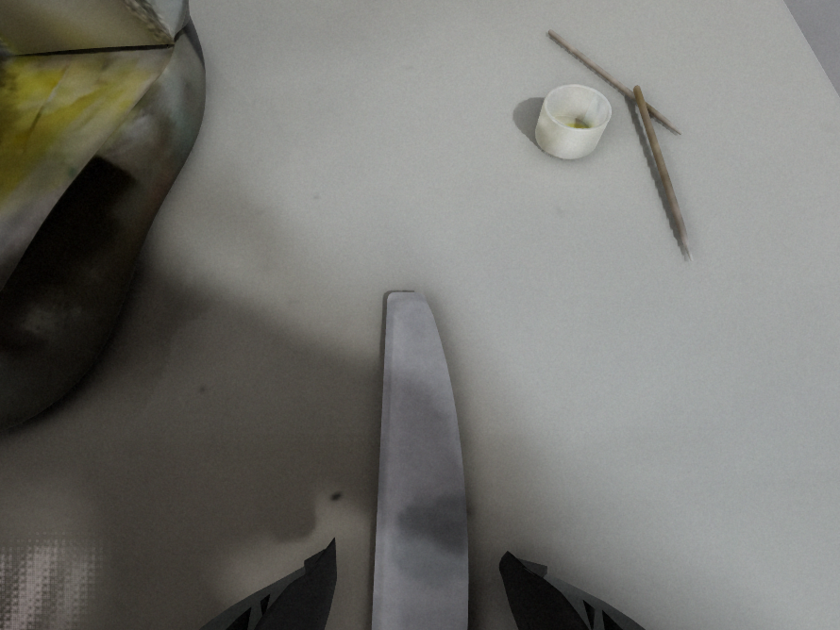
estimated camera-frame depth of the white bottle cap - 0.198 m.
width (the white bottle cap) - 0.031 m.
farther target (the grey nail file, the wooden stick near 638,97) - The wooden stick.
